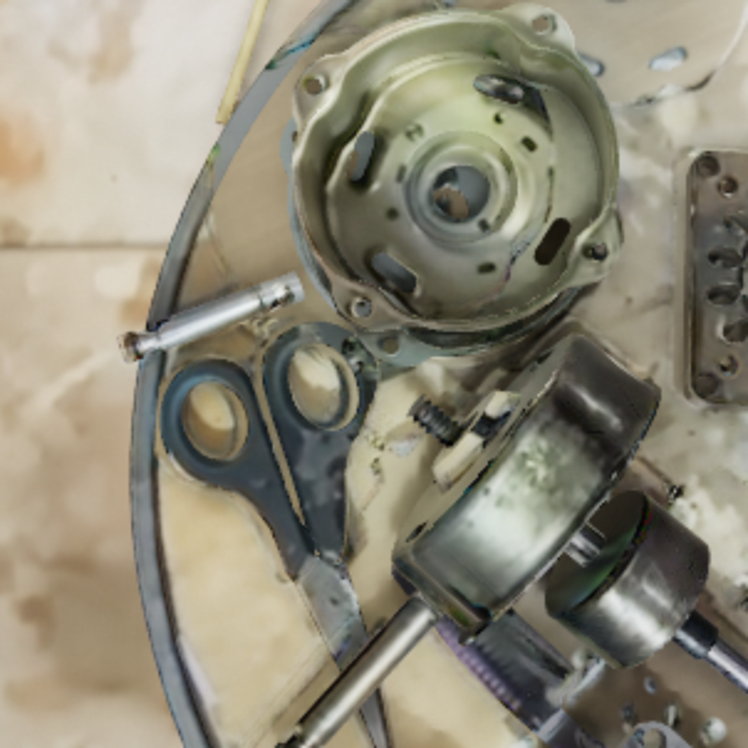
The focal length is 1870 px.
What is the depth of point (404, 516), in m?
0.541
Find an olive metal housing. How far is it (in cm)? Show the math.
Pixel: (481, 261)
Opposite edges: (292, 185), (619, 156)
Size in pixels = sqrt((619 - 292)^2 + (185 - 156)^2) = 328 px
Physical size: about 9.0 cm
Depth = focal length * physical size / size in pixels = 1870 * 9.0 / 328 = 51.3 cm
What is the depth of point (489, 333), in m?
0.554
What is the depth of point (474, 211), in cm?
56.0
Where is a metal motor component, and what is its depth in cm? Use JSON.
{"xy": [479, 508], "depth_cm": 46.2}
